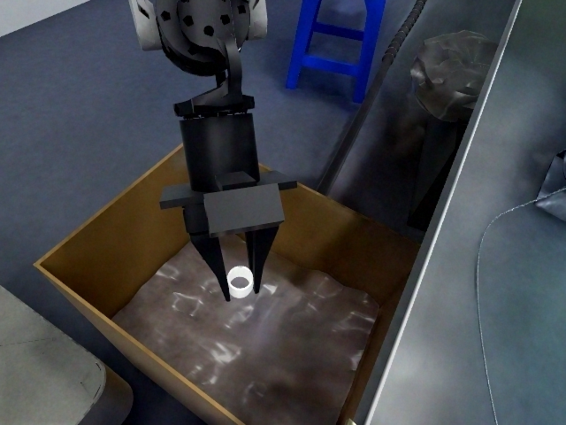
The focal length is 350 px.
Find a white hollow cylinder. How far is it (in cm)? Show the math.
Position in the image: (233, 274)
Opposite edges: (238, 266), (242, 297)
Size in the image = √((242 - 238)² + (297 - 266)²) = 31 px
Real size ≈ 2.7 cm
Depth = focal length × real size / size in the image = 350 × 2.7 / 31 = 30.5 cm
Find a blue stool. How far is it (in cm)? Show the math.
Position in the image: (363, 76)
Opposite edges: (295, 35), (373, 52)
Size in the image = √((373 - 295)² + (52 - 35)²) = 80 px
Real size ≈ 31.2 cm
Depth = focal length × real size / size in the image = 350 × 31.2 / 80 = 136.5 cm
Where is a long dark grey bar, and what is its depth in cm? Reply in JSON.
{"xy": [344, 147], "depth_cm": 129.1}
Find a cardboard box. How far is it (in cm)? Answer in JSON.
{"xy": [129, 242], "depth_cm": 57.1}
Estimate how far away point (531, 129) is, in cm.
28.1
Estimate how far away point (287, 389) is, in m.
0.579
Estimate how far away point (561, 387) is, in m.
0.163
